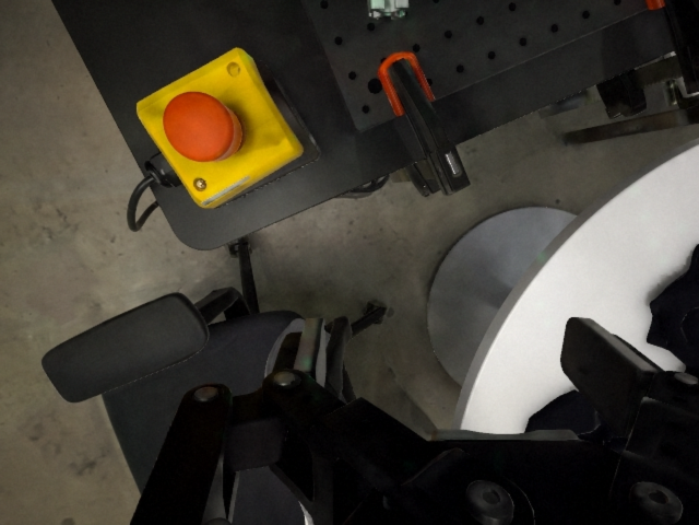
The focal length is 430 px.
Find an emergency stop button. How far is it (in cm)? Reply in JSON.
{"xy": [211, 128], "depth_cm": 23.0}
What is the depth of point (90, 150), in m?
1.083
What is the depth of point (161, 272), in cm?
115.5
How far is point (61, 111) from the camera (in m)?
1.060
